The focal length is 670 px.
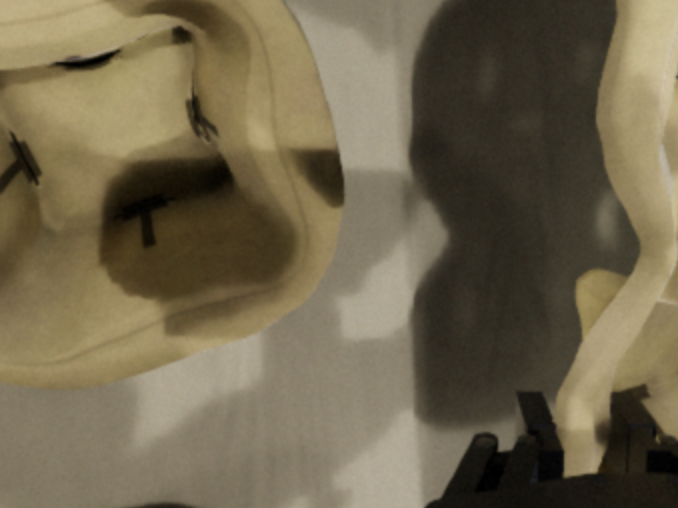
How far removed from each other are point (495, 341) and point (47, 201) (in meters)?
0.216

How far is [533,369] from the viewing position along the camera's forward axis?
1.154ft

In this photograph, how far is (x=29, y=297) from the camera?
7.52 inches

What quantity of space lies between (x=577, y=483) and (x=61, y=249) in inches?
5.92

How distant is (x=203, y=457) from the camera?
32.0cm

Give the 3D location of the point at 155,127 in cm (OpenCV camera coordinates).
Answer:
(-5.1, -3.6, 19.3)

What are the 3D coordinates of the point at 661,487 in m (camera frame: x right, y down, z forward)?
(0.063, 0.045, 0.130)

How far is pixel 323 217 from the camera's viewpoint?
18.1 centimetres

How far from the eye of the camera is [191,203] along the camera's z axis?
0.208m

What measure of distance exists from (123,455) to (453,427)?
15.6cm

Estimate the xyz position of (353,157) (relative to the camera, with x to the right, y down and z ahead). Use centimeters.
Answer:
(0.6, -3.9, 26.5)

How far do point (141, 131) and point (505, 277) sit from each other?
0.619 ft

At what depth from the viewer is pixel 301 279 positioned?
0.621ft

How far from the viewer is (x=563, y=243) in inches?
12.42

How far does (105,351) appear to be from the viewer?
7.37 inches

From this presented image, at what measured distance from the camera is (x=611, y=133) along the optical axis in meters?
0.125
